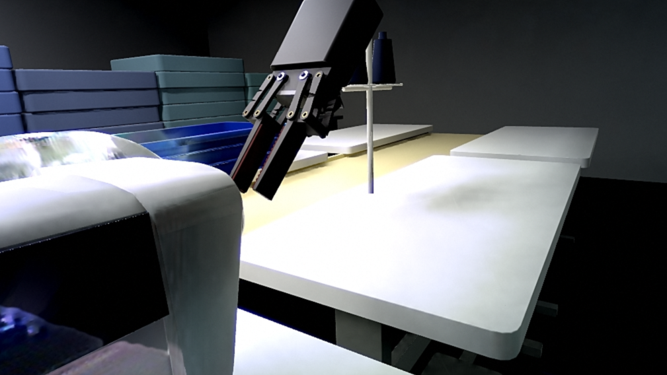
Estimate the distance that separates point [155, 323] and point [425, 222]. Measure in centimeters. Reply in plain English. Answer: distance from point [155, 323] to point [425, 222] is roughly 70.7 cm
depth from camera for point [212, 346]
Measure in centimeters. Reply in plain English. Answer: The distance from the camera to point [212, 346] is 28.2 cm.
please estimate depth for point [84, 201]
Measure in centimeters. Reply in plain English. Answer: The estimated depth of point [84, 201] from the camera is 23.3 cm.
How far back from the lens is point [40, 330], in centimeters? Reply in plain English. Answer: The distance from the camera to point [40, 330] is 20.3 cm.
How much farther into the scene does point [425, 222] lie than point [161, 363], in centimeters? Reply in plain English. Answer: Along the optical axis, point [425, 222] is offset behind point [161, 363] by 62.6 cm.
